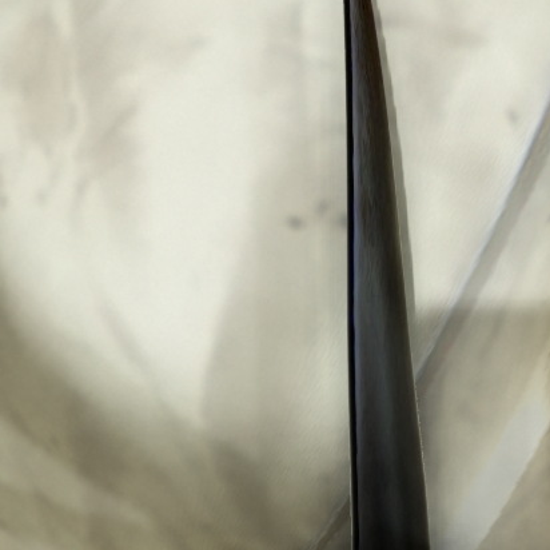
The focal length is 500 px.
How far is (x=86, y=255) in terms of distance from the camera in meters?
0.084

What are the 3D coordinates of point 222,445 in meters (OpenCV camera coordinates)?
(-0.009, 0.028, 0.080)

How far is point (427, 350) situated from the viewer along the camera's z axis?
0.242 feet

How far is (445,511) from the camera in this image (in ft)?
0.246

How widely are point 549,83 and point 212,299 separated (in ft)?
0.212

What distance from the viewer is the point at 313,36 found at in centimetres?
7.3

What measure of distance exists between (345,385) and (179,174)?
43 mm

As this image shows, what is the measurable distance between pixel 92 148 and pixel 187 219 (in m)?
0.023

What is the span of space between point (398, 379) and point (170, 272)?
39 millimetres

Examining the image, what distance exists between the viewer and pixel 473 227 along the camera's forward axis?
7.1 cm

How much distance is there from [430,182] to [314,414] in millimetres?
41

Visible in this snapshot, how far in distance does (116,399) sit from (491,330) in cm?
6.4

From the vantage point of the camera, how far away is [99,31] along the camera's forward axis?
8.1cm

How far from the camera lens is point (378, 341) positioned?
2.55 inches

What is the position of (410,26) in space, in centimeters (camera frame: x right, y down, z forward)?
(2.1, -4.0, 7.1)

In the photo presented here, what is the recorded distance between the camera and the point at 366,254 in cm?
6.4

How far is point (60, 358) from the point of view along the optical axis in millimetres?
85

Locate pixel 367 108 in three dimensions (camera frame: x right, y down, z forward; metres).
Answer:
(0.012, -0.022, 0.062)
